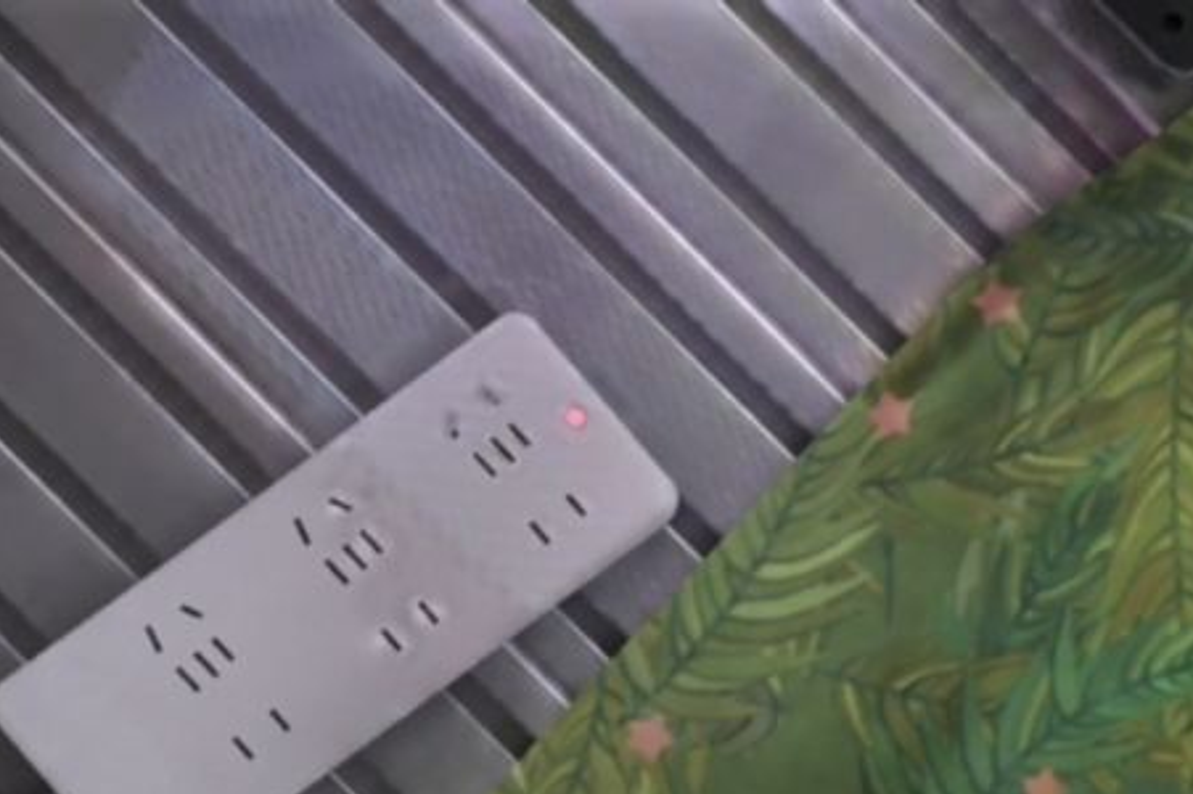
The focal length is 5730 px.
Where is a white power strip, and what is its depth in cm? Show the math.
Location: (458, 483)
Endpoints: (257, 497), (412, 709)
Span in pixels = sqrt((412 - 257)^2 + (709 - 497)^2) = 263 px
Actual span ≈ 7.5 cm
Distance = focal length * actual span / span in pixels = 5730 * 7.5 / 263 = 163.4 cm
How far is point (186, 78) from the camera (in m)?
1.667
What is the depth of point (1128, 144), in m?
1.673
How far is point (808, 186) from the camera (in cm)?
167.0
